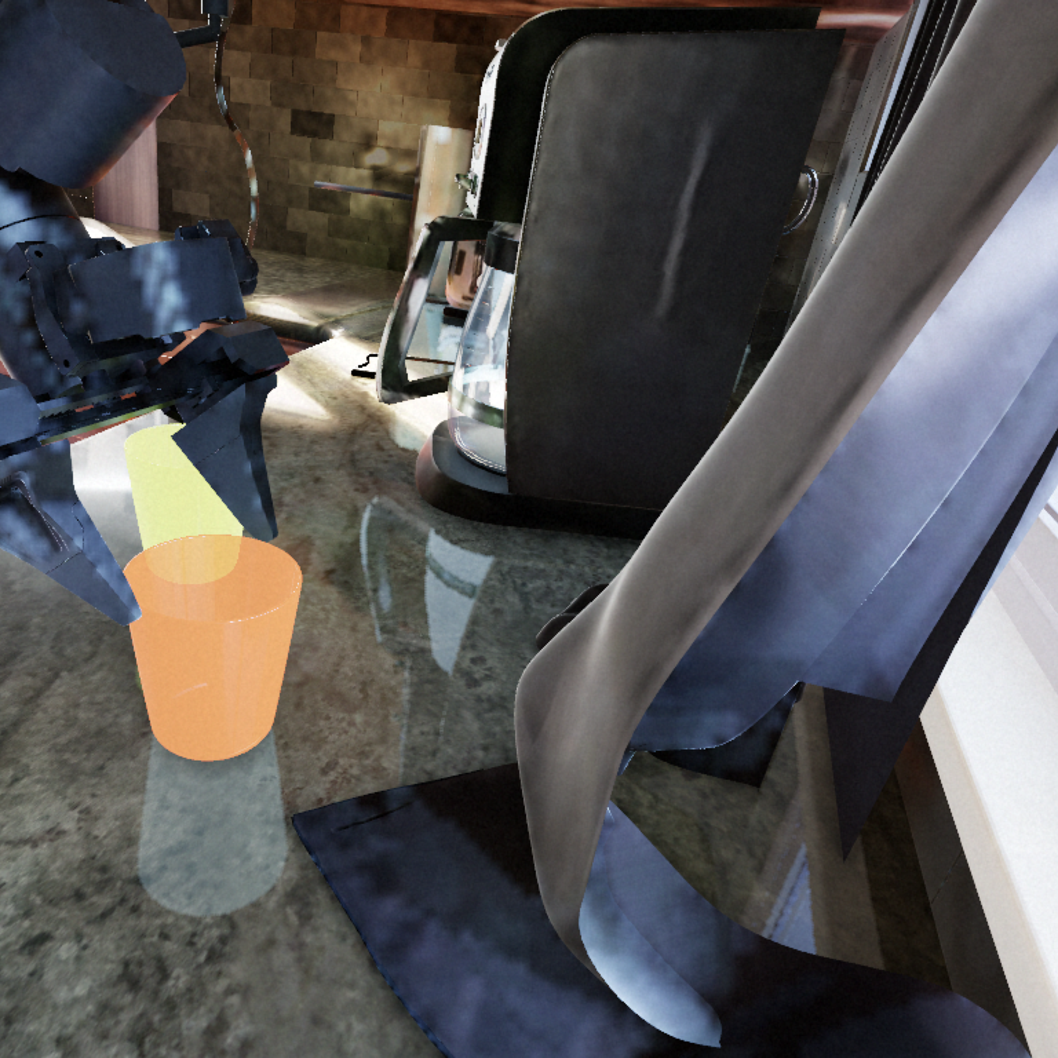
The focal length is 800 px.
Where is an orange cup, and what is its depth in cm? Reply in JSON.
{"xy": [197, 661], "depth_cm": 32.4}
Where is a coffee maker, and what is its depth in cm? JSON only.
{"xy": [710, 116], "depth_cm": 49.8}
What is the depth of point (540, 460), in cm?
60.0
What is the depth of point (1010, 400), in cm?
26.5
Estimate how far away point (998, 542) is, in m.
0.289
